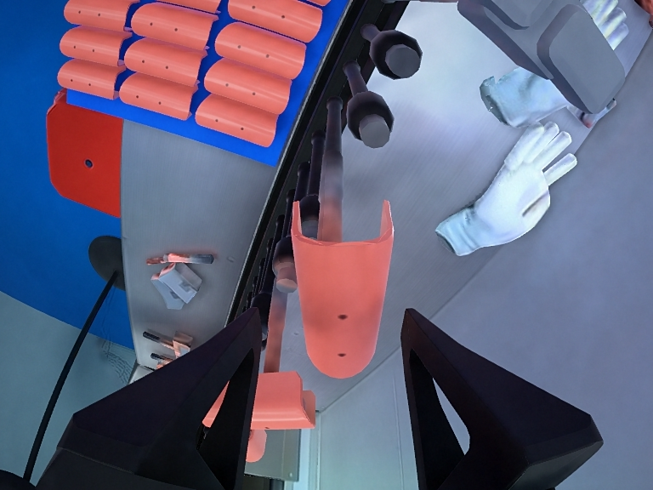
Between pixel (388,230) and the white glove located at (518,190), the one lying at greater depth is the white glove located at (518,190).
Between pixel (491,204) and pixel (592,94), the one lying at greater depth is pixel (491,204).
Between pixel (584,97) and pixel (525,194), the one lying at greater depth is pixel (525,194).
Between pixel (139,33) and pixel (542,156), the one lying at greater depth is pixel (542,156).
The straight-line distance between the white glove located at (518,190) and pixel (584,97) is 30.1 cm.
